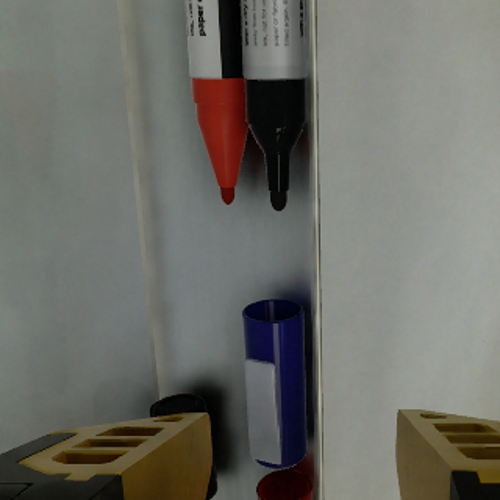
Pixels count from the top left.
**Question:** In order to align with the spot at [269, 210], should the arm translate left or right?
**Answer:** left

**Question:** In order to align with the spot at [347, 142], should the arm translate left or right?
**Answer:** right

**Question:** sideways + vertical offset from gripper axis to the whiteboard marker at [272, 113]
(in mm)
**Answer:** left 8 and up 74

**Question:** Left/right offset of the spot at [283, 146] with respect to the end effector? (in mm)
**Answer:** left 5

